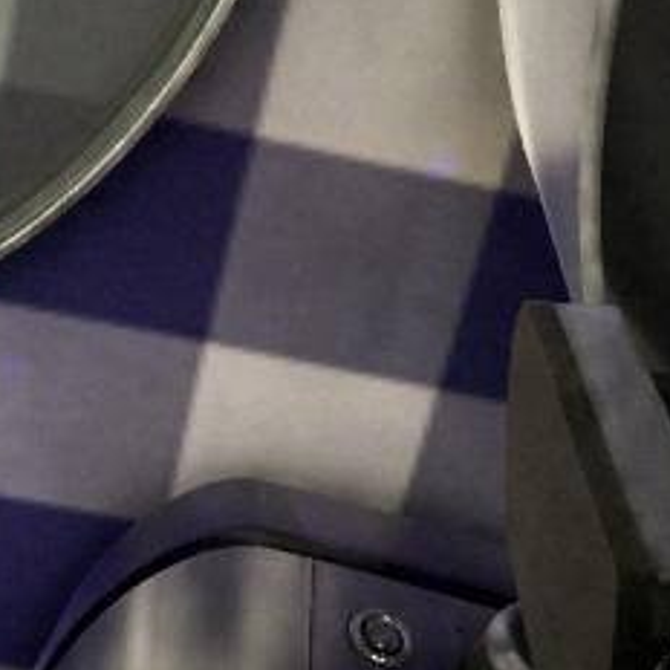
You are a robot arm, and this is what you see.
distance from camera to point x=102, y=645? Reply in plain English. 302 mm, roughly.
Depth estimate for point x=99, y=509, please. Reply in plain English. Looks like 331 mm.
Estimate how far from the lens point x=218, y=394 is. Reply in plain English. It's roughly 321 mm from the lens.
